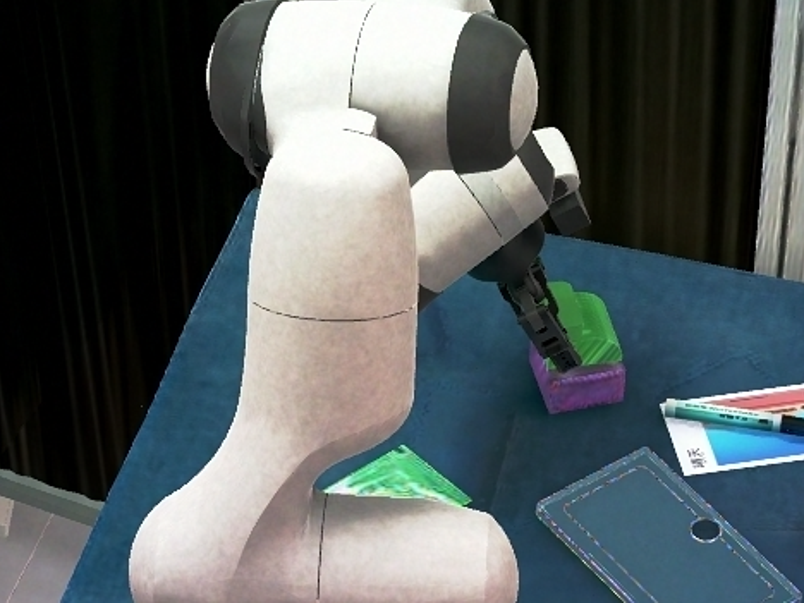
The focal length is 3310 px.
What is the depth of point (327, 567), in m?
2.14
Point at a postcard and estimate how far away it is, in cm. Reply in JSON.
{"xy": [712, 447], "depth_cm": 279.1}
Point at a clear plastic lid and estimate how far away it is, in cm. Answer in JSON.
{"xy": [607, 533], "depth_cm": 270.1}
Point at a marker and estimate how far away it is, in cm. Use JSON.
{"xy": [708, 416], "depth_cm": 280.1}
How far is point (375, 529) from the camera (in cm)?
215.3
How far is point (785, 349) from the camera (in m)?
2.89
